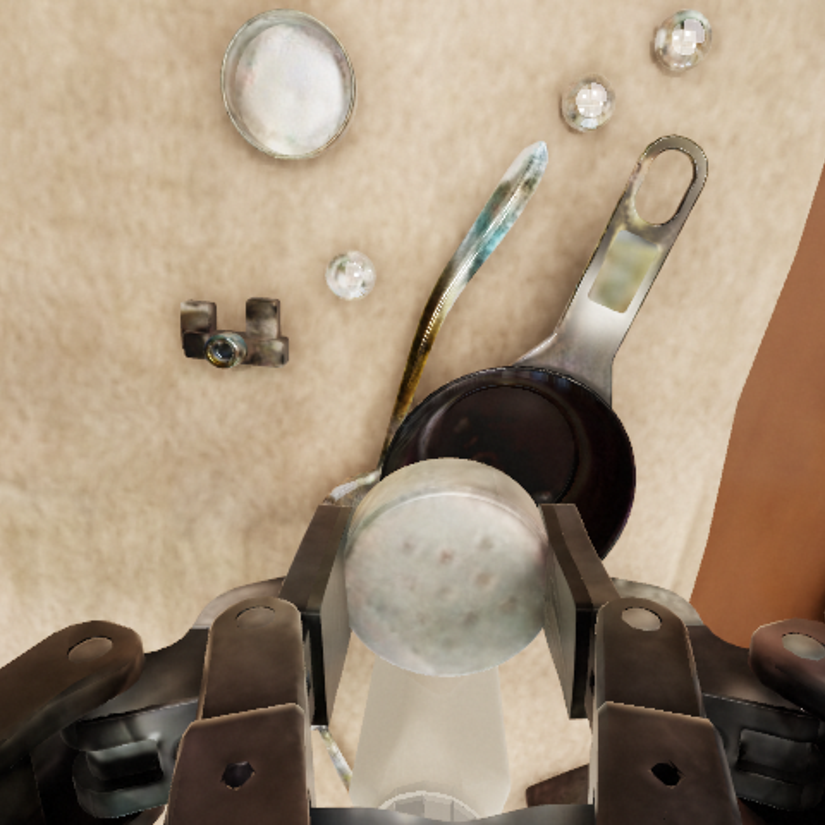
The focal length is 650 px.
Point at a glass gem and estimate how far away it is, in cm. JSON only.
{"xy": [585, 103], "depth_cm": 21.8}
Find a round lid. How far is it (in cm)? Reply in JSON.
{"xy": [279, 114], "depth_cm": 22.4}
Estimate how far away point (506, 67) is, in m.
0.222
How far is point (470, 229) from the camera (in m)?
0.233
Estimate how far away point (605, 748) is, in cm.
6.0
